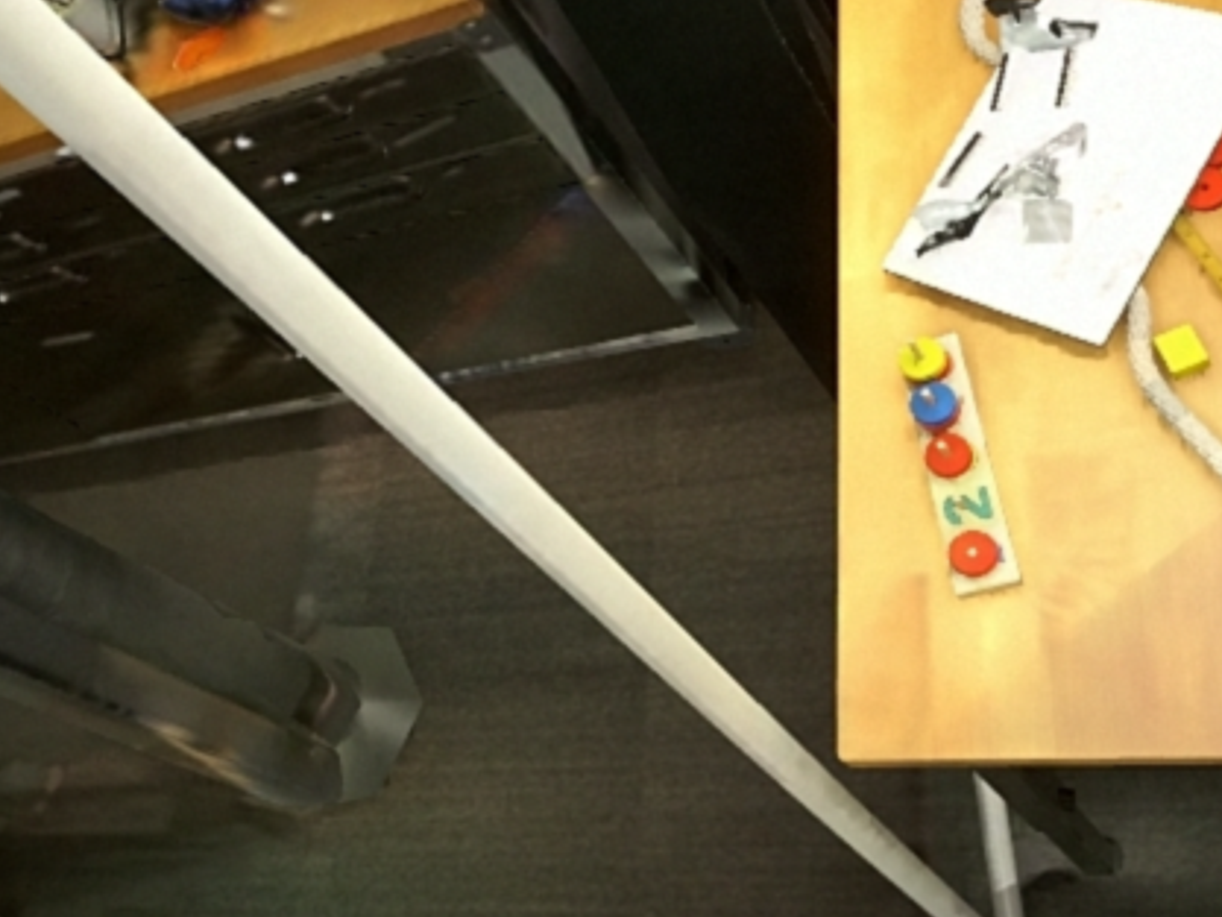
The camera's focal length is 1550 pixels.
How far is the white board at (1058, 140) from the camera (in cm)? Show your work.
Actual size ≈ 19.6 cm
Edge pixels: (973, 108), (1192, 191)
Size in pixels = √((1192 - 973)² + (191 - 108)²) = 234 px
Depth = focal length · actual size / size in pixels = 1550 · 19.6 / 234 = 129.8 cm
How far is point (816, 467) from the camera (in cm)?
223.1
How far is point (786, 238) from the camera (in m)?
1.844
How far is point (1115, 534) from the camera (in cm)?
112.7
